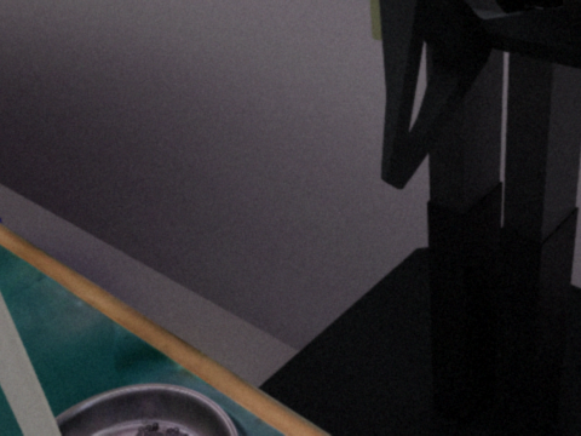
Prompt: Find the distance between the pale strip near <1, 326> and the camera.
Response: The camera is 125 millimetres from the pale strip near <1, 326>.

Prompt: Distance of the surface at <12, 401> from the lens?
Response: That's 133 millimetres.

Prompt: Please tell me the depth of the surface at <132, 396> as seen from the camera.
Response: About 505 millimetres.

